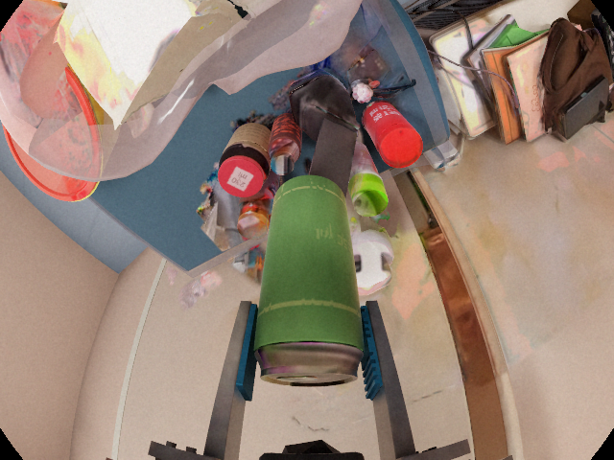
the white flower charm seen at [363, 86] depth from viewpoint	25.1 cm
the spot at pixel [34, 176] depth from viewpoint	22.1 cm
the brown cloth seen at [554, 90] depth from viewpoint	21.8 cm
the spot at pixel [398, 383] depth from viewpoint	8.5 cm
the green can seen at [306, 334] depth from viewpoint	9.4 cm
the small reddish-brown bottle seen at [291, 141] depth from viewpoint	24.3 cm
